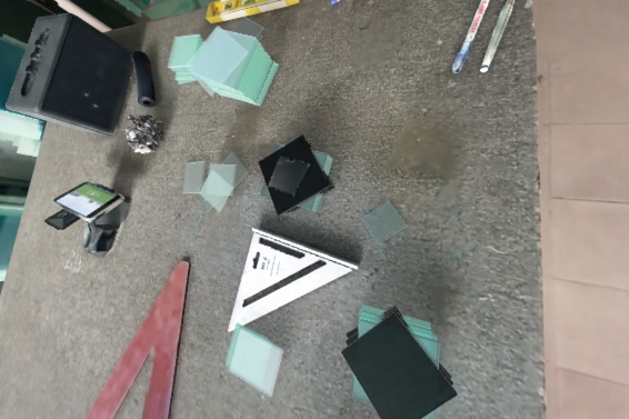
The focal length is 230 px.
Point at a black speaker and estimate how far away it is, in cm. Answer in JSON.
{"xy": [79, 83], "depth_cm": 52.6}
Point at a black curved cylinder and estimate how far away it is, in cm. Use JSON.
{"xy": [143, 68], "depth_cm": 57.1}
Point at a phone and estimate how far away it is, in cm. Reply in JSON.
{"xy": [96, 200], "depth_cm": 50.1}
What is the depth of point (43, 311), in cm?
59.7
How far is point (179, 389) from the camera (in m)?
0.432
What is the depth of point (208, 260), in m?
0.457
